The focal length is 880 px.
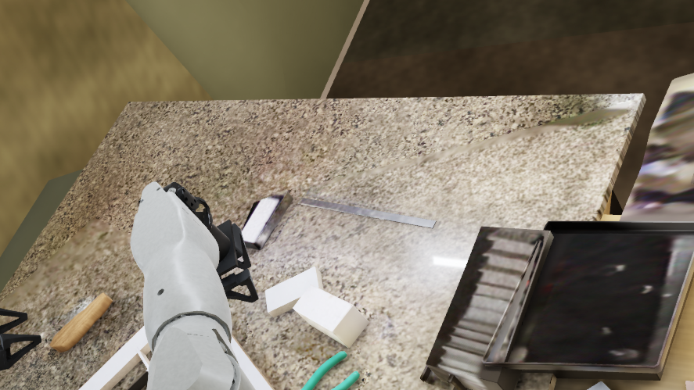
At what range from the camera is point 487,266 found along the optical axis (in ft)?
4.12

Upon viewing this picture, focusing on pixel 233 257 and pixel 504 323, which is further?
pixel 233 257

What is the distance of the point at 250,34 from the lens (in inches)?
123.50

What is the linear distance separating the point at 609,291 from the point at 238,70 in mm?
2136

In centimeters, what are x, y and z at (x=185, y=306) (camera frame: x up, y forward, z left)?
(-13.1, 102.7, 19.0)

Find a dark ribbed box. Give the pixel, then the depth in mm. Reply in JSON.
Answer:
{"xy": [494, 282], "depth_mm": 1235}

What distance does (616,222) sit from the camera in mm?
1192

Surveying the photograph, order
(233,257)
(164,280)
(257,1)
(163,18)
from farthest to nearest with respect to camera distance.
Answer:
1. (257,1)
2. (163,18)
3. (233,257)
4. (164,280)

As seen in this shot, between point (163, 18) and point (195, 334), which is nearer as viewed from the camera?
point (195, 334)

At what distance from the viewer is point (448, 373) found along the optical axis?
1.20 meters

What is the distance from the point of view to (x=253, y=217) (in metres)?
1.64

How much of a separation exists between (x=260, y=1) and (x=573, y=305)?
227.0 centimetres

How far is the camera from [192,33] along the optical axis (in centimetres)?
290.1

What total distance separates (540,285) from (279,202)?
23.07 inches

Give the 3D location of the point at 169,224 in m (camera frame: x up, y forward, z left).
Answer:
(-0.040, 1.177, 0.239)

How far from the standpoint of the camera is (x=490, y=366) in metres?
1.17

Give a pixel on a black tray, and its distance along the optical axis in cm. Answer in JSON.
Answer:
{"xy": [612, 287], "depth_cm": 115.5}

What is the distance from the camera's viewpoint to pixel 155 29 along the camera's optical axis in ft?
9.08

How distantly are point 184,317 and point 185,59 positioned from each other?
197.6 centimetres
